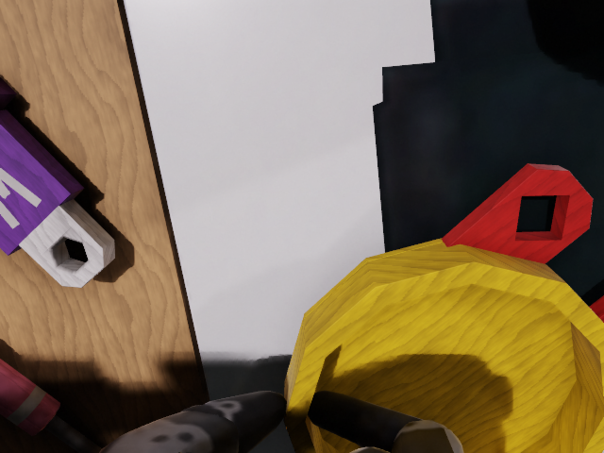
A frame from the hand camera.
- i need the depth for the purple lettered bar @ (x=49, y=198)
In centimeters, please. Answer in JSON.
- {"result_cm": 16.8}
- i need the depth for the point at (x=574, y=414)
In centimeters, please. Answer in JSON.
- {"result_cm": 17.0}
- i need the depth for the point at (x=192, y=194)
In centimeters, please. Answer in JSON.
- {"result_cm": 18.2}
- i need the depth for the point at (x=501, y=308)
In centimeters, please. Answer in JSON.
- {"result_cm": 16.2}
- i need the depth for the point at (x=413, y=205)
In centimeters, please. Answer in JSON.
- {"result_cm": 18.0}
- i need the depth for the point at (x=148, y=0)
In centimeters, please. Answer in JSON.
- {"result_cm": 16.4}
